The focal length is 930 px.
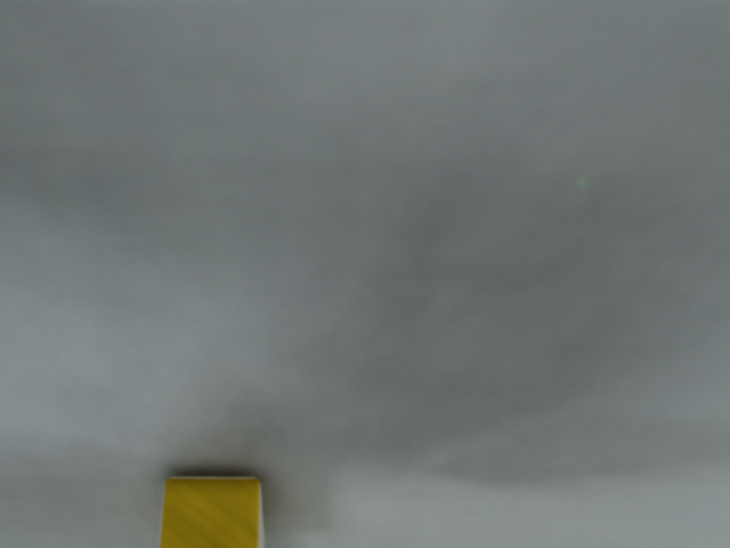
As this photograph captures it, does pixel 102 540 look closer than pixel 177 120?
No

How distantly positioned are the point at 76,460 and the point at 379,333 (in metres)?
0.044

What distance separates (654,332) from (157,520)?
0.239 ft

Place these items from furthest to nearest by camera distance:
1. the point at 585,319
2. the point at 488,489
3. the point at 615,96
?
the point at 488,489 > the point at 585,319 > the point at 615,96

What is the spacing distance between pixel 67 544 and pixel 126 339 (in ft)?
0.217

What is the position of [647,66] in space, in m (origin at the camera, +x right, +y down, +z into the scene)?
(0.016, -0.012, 0.052)

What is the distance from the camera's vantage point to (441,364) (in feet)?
0.276

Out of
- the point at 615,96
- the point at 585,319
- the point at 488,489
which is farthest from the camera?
the point at 488,489

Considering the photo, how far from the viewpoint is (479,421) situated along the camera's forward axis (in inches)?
3.77

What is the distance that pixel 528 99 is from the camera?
54mm

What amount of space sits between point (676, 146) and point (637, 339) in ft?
0.088

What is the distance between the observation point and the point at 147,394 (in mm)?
88

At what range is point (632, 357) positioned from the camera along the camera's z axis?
3.30 inches

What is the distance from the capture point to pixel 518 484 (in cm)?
11.3

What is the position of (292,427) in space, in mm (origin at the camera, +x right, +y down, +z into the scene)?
(-7, 16, 96)

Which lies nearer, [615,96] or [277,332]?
[615,96]

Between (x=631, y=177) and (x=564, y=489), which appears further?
(x=564, y=489)

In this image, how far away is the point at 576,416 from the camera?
0.312 feet

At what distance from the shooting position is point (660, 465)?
4.28 inches

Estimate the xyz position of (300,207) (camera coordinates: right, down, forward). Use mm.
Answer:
(-4, -4, 62)

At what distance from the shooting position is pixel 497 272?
7.0 cm

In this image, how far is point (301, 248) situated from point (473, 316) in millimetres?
17

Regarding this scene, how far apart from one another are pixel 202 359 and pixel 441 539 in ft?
0.215
